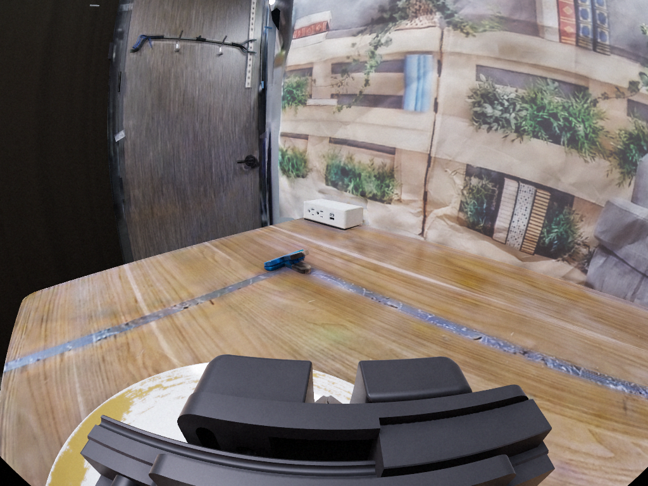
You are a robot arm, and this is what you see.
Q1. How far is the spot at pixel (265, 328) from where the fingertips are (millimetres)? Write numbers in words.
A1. one hundred sixty-five millimetres

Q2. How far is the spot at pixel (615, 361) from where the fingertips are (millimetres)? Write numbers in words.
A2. three hundred forty-nine millimetres

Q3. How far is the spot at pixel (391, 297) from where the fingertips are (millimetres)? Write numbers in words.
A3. two hundred thirty-five millimetres

